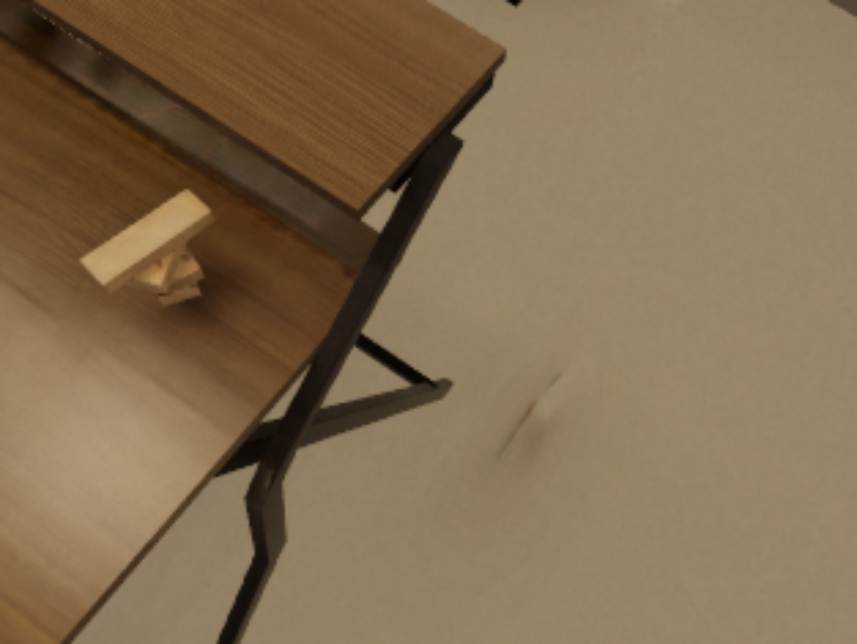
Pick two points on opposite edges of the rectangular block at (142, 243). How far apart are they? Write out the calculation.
True span ~ 9.5 cm
Edge pixels: (94, 276), (205, 203)
Apparent span = sqrt((205 - 94)**2 + (276 - 203)**2) = 133 px
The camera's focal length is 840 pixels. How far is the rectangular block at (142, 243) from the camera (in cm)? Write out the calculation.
Depth = focal length * true span / apparent span = 840 * 9.5 / 133 = 60.0 cm
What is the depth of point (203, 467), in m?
0.651
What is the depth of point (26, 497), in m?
0.624
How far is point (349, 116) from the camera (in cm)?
64.4
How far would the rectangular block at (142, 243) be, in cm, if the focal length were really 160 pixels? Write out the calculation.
Depth = focal length * true span / apparent span = 160 * 9.5 / 133 = 11.4 cm
